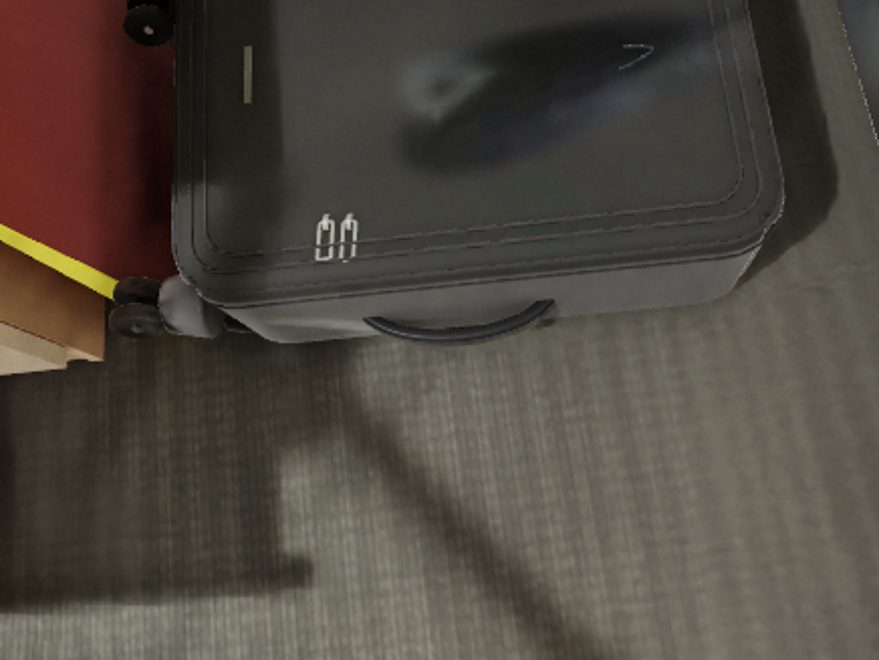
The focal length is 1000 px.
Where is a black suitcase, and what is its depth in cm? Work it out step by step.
Position in the image: (644, 128)
Opposite edges: (173, 163), (768, 100)
Span in pixels = sqrt((768 - 173)^2 + (163 - 100)^2) = 598 px
Actual span: about 50.1 cm
Distance from the camera = focal length * actual span / span in pixels = 1000 * 50.1 / 598 = 83.8 cm
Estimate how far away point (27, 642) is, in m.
0.967
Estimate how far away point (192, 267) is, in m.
0.835
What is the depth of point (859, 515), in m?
0.894
